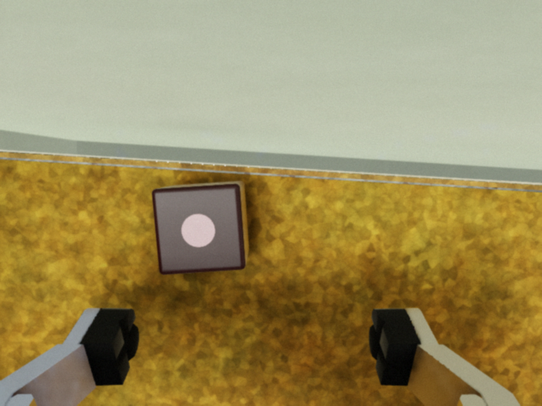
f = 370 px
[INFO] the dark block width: 4 cm.
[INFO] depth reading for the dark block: 15 cm.
